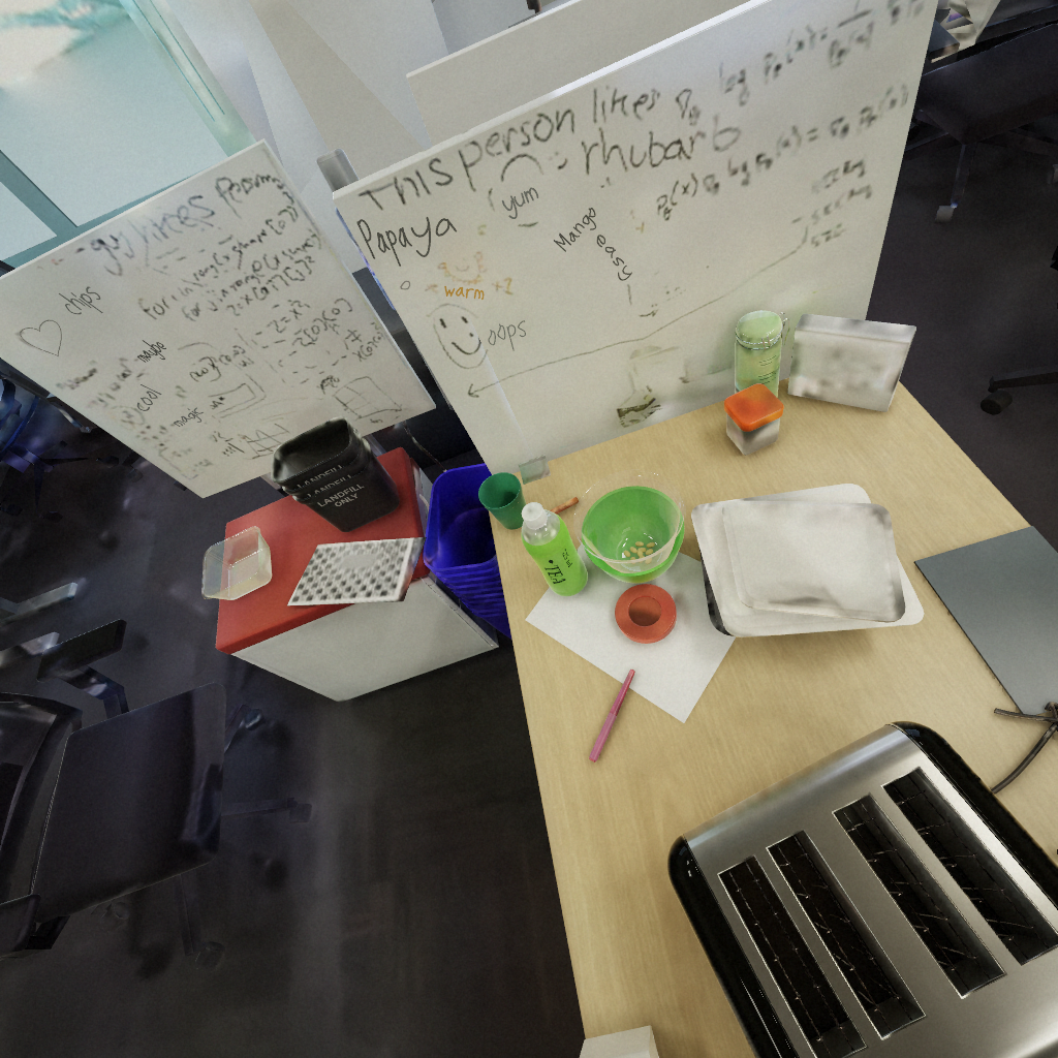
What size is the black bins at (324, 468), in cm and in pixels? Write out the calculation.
Actual size ≈ 25.9 cm
Opposite edges: (301, 433), (363, 525)
Size in the image = √((363 - 301)² + (525 - 433)²) = 111 px
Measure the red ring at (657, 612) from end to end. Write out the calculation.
Actual size ≈ 9.0 cm
Opposite edges: (615, 613), (676, 613)
Size in the image = 676 - 615 = 61 px
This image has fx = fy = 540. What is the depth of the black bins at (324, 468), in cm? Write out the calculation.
Depth = focal length · actual size / size in the image = 540 · 25.9 / 111 = 126.0 cm
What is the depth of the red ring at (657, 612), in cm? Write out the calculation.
Depth = focal length · actual size / size in the image = 540 · 9.0 / 61 = 79.7 cm
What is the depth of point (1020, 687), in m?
0.636
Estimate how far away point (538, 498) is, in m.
1.005
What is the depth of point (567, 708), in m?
0.788
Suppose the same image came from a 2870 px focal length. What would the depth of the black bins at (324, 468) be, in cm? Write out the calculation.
Depth = focal length · actual size / size in the image = 2870 · 25.9 / 111 = 669.7 cm
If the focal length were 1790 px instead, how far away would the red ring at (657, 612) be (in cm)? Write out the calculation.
Depth = focal length · actual size / size in the image = 1790 · 9.0 / 61 = 264.1 cm
